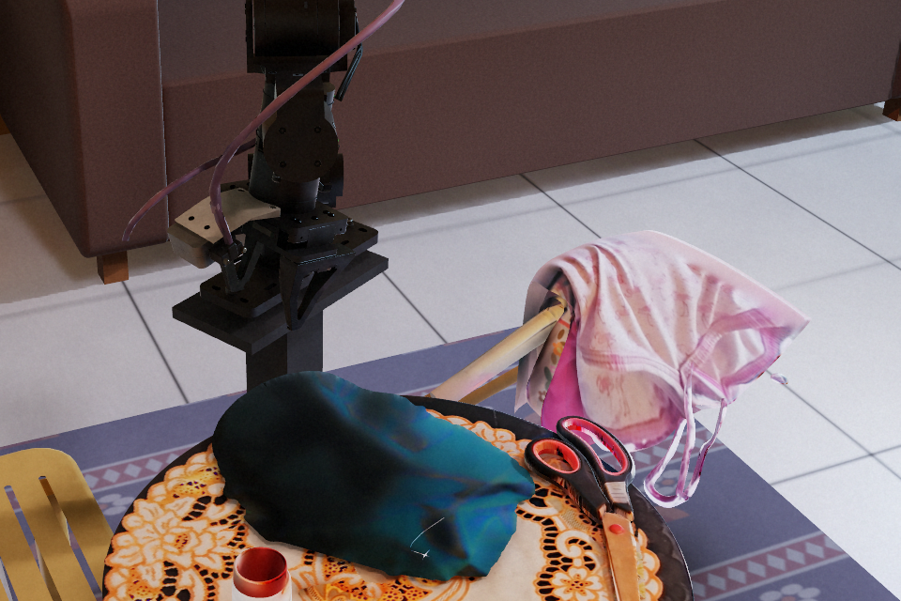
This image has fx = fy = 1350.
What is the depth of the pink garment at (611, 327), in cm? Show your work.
Physical size ≈ 22.2 cm
Edge pixels: (535, 275), (727, 405)
Apparent size = √((727 − 535)² + (405 − 275)²) = 232 px
Distance from the camera = focal length × physical size ÷ apparent size = 1350 × 22.2 ÷ 232 = 129.2 cm
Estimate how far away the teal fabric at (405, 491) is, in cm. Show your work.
Physical size ≈ 26.4 cm
Edge pixels: (215, 429), (516, 527)
Apparent size = √((516 − 215)² + (527 − 429)²) = 317 px
Distance from the camera = focal length × physical size ÷ apparent size = 1350 × 26.4 ÷ 317 = 112.4 cm
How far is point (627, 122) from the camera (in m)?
2.988
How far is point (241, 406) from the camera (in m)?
1.166
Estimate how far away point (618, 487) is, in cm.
105.4
